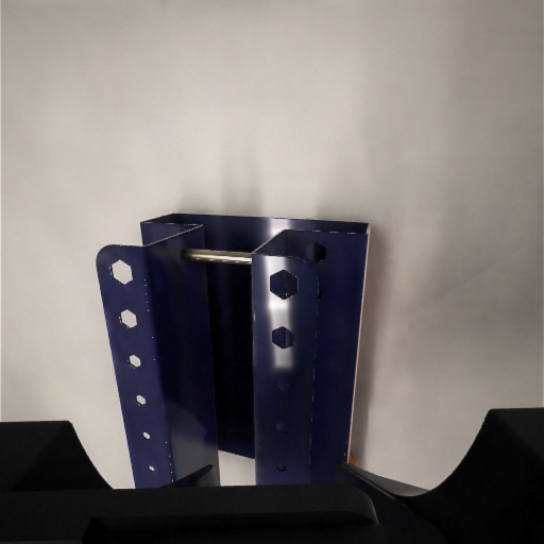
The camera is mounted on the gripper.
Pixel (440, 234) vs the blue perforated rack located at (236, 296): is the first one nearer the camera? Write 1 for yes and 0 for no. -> 1
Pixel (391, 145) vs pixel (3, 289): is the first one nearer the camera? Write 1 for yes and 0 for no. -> 1
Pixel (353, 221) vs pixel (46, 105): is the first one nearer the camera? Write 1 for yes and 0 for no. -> 1
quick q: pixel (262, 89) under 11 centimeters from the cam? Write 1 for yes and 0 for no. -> 0
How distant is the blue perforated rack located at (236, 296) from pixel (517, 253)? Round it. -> 16 centimeters
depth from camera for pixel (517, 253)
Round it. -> 17 centimeters
